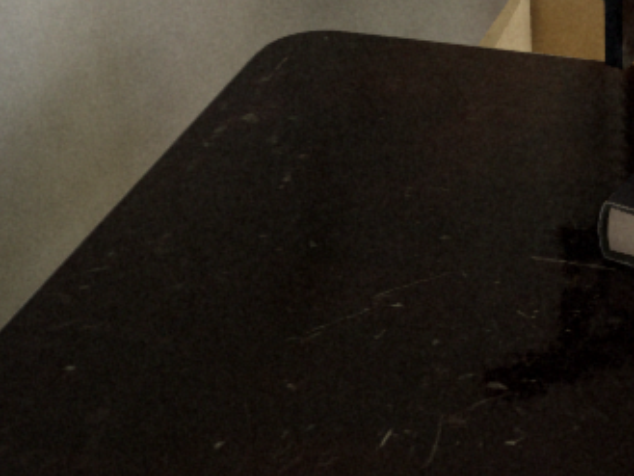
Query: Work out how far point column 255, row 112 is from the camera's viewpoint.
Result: 787mm
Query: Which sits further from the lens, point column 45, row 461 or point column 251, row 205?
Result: point column 251, row 205
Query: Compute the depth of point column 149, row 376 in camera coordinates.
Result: 630mm
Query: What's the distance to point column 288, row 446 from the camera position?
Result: 590mm
